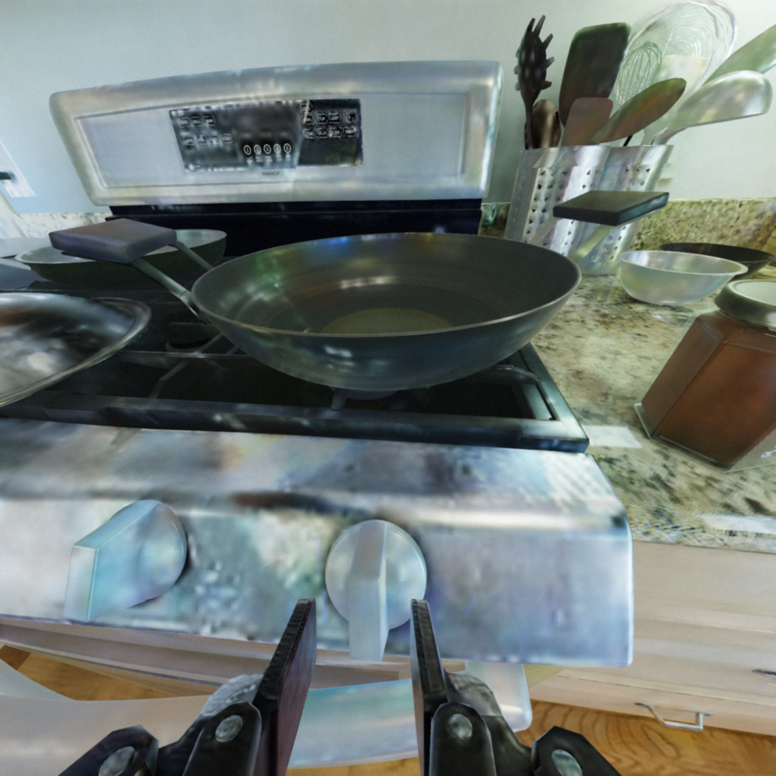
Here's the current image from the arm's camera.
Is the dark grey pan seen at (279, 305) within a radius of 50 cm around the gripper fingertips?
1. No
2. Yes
2

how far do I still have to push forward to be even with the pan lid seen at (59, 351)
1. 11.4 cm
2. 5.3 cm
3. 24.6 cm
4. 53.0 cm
1

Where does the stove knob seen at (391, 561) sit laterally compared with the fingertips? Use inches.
Right by 0.4 in

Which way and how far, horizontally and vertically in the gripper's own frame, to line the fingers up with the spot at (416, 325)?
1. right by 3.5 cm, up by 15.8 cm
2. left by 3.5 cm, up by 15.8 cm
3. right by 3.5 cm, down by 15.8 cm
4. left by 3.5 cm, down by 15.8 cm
1

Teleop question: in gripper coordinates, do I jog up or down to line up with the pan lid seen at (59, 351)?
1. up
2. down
1

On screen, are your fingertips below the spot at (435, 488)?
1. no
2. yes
2

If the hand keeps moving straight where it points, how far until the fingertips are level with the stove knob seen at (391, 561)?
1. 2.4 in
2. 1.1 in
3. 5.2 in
2

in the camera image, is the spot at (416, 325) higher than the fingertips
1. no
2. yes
2

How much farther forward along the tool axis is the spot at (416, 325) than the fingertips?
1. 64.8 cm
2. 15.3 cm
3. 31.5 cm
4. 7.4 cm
2

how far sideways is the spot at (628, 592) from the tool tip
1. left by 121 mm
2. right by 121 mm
2

